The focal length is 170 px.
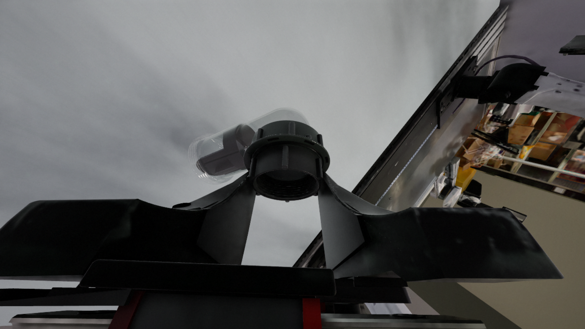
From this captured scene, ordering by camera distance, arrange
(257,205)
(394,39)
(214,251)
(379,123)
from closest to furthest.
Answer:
(214,251) < (257,205) < (394,39) < (379,123)

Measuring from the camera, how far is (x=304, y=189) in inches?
5.84

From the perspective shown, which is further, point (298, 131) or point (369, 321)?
point (298, 131)

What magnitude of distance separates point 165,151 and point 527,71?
2.539 feet

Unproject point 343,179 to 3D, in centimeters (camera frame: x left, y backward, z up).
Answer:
(-12.2, -41.7, -3.6)

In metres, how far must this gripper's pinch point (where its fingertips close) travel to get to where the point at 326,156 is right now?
0.034

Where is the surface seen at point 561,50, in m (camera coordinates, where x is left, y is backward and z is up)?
(-0.345, -0.223, 0.145)

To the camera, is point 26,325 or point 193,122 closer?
point 26,325

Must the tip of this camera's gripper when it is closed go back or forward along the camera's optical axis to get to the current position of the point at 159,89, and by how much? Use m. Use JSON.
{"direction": "forward", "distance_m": 0.034}

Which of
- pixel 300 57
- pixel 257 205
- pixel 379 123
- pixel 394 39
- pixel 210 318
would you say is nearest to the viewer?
pixel 210 318

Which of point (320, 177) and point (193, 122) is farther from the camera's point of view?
point (193, 122)

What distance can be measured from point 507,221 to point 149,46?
0.251m

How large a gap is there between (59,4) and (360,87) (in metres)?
0.367

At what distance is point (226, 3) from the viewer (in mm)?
181

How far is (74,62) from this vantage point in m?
0.144

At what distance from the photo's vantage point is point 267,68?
0.228 meters

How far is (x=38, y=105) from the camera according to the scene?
0.142 metres

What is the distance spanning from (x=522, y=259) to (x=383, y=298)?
50 mm

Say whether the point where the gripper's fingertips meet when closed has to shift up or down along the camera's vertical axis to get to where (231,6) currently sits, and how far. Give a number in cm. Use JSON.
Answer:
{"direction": "up", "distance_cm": 17.1}

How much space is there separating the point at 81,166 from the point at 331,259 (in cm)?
24.3

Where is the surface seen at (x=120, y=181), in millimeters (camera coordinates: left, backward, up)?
(187, -189, -18)

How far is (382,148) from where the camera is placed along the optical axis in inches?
18.14

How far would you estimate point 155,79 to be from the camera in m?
0.174

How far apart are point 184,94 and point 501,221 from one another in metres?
0.241

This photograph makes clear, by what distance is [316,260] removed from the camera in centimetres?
46.6

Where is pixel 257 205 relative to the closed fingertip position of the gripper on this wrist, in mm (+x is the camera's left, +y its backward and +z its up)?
(56, -161, -68)

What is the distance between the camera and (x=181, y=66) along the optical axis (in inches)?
7.11
